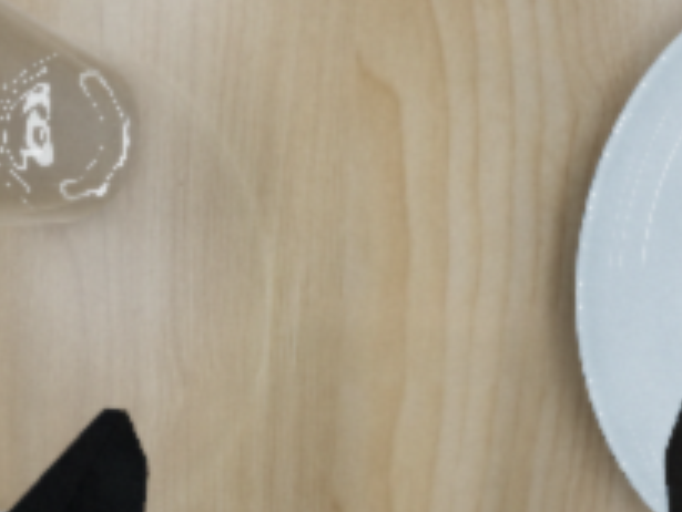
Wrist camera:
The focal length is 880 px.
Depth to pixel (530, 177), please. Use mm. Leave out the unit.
256

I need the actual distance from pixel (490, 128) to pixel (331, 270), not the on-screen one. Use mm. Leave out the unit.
64

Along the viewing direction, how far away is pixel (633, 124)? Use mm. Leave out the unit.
236

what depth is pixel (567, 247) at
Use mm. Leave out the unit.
256

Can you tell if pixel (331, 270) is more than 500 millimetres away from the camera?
No.

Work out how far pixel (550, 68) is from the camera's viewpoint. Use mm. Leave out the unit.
254

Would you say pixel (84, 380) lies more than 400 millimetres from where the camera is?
No.

